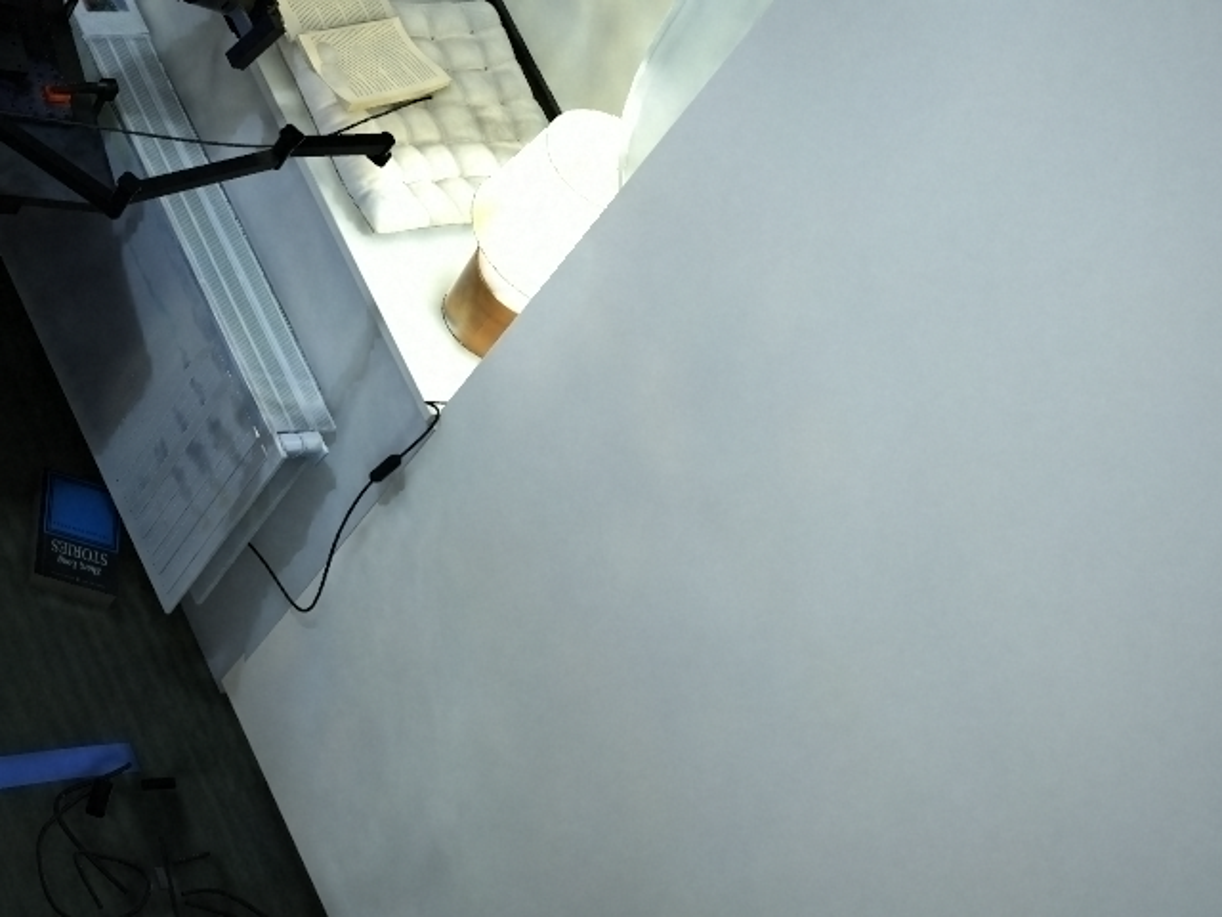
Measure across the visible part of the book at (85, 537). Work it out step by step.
Actual size ≈ 14.0 cm
Endpoints: (30, 533), (120, 541)
Size in the image = √((120 - 30)² + (541 - 533)²) = 90 px
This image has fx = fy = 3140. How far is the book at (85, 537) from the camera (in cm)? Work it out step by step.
Distance = focal length · actual size / size in the image = 3140 · 14.0 / 90 = 488.4 cm
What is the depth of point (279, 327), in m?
4.62
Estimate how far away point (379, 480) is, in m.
4.46
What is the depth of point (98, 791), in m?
4.63
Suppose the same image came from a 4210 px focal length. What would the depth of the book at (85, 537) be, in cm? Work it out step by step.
Distance = focal length · actual size / size in the image = 4210 · 14.0 / 90 = 654.9 cm
